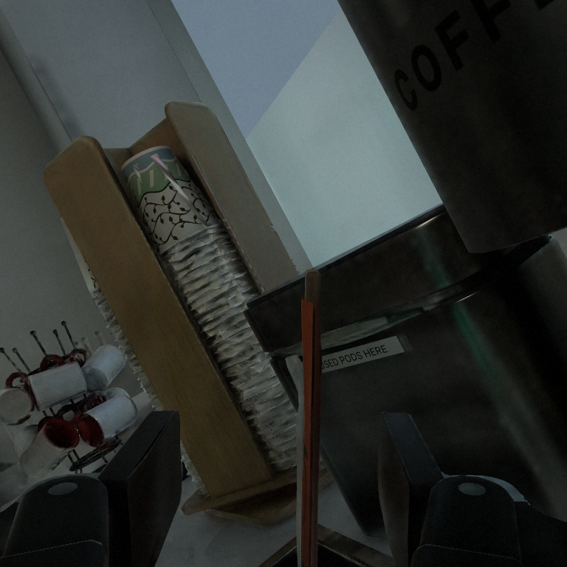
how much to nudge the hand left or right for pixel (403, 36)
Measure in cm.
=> 3.0 cm to the right
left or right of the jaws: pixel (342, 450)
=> right
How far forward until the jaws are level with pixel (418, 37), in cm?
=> 1.7 cm
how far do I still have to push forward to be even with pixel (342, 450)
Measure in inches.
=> 11.5 in
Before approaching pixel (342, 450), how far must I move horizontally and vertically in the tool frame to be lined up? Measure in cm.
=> 3.5 cm to the right; 13.0 cm down
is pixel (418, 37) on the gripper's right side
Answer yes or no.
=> yes
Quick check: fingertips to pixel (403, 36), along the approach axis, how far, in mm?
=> 21 mm
